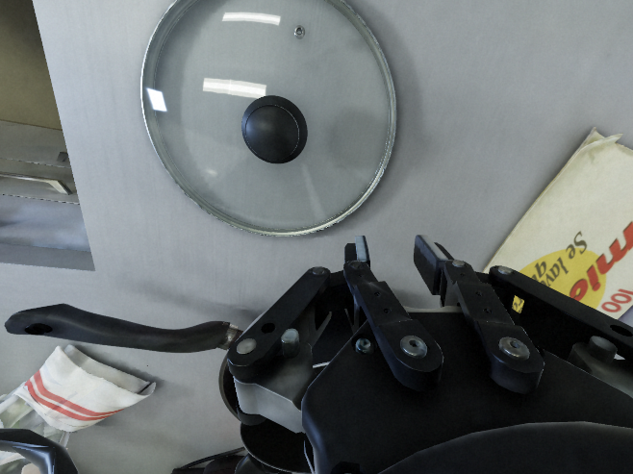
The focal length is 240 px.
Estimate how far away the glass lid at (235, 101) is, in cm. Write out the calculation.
True size ~ 24.1 cm
Edges: (141, 101), (396, 101)
Apparent size = 396 - 141 = 255 px
Depth = focal length * true size / apparent size = 240 * 24.1 / 255 = 22.7 cm
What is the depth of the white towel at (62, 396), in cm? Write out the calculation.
True size ~ 11.4 cm
Edges: (43, 364), (82, 428)
Apparent size = sqrt((82 - 43)**2 + (428 - 364)**2) = 75 px
Depth = focal length * true size / apparent size = 240 * 11.4 / 75 = 36.5 cm
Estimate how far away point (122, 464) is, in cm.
48.8
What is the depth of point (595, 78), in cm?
26.6
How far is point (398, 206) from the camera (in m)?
0.308
